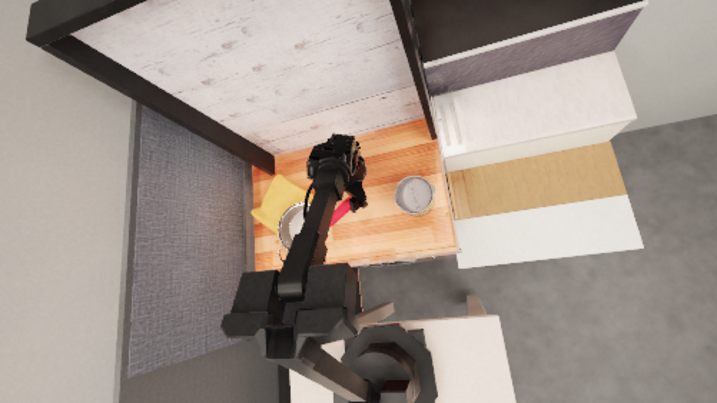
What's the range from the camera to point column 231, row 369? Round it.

0.58m

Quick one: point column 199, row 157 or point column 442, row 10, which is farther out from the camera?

Point column 199, row 157

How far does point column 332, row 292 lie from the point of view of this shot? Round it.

0.26m

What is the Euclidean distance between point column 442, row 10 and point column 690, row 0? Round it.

0.50m

